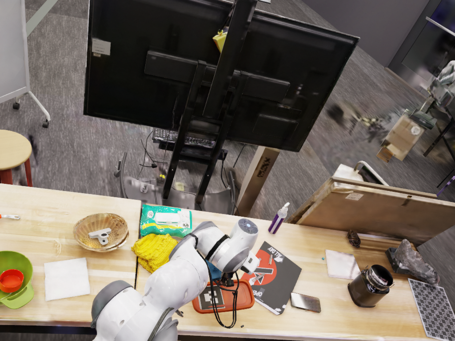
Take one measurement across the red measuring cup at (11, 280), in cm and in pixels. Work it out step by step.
True size: about 8.0 cm
Edges: (11, 269), (11, 292)
Apparent size = 292 - 269 = 23 px
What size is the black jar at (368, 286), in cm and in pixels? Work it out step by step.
True size: about 21.2 cm
Edges: (353, 302), (387, 269)
Apparent size = sqrt((387 - 353)^2 + (302 - 269)^2) = 47 px
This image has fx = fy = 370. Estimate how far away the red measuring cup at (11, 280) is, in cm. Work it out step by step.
Distance = focal length * true size / apparent size = 370 * 8.0 / 23 = 128.7 cm
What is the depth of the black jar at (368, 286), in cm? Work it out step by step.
Distance = focal length * true size / apparent size = 370 * 21.2 / 47 = 166.9 cm
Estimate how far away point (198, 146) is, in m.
2.556
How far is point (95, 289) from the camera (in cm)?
138.4
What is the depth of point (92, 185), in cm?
300.0
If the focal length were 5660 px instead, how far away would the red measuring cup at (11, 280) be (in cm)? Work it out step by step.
Distance = focal length * true size / apparent size = 5660 * 8.0 / 23 = 1968.7 cm
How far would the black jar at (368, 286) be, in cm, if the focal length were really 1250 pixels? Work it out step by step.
Distance = focal length * true size / apparent size = 1250 * 21.2 / 47 = 563.8 cm
